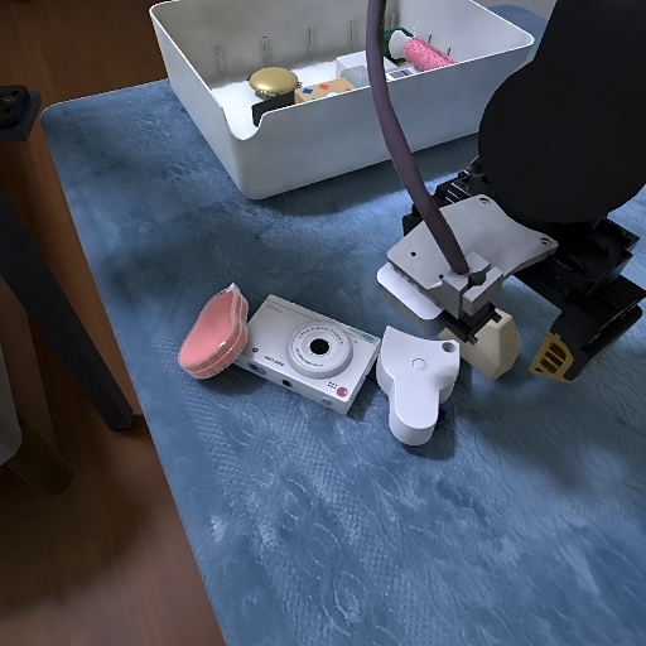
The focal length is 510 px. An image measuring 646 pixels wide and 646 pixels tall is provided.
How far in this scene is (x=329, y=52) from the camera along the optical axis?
25.66 inches

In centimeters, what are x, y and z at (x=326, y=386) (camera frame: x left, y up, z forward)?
(-0.2, -4.2, 33.1)

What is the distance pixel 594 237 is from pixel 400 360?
0.135m

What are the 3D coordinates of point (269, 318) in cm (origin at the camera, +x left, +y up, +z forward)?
(3.9, 0.3, 36.5)

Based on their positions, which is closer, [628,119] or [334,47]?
[628,119]

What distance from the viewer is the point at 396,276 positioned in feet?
0.871

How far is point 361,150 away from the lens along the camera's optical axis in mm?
482

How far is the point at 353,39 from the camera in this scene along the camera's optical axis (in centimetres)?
65.5

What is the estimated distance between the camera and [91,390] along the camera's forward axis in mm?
935

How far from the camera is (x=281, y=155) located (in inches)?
17.36

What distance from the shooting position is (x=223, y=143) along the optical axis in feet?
1.473

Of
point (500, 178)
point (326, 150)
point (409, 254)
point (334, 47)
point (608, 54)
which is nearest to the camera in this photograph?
point (608, 54)

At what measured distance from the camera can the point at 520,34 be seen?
0.505 m

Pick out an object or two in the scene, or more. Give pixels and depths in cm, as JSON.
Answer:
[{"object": "pink roller", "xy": [415, 47], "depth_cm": 54.7}, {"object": "gold round compact mirror", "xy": [261, 77], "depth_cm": 57.9}]

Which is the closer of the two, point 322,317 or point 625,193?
point 625,193

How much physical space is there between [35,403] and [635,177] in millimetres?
1116

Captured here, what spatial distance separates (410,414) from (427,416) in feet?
0.033

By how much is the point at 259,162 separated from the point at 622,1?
1.082 feet
